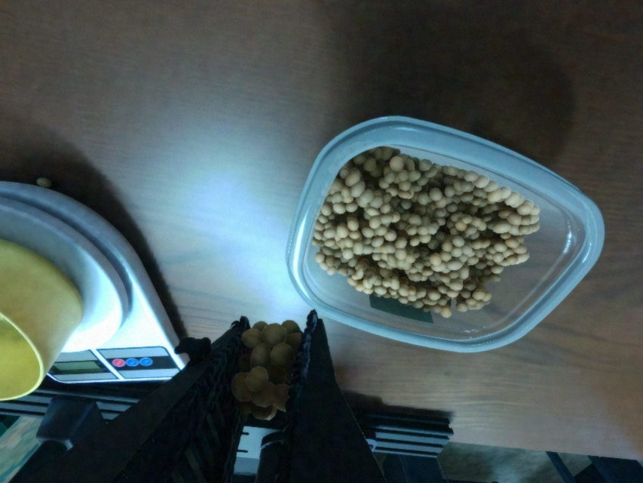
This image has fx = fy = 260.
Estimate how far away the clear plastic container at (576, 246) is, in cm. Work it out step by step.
Actual size ≈ 12.3 cm
Edges: (410, 343), (479, 137)
Size in the image = sqrt((479 - 410)^2 + (343 - 137)^2) = 217 px
Distance from the camera = focal length * actual size / size in the image = 260 * 12.3 / 217 = 14.7 cm
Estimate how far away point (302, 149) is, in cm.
18.5
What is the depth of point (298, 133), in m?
0.180
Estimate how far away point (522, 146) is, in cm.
18.3
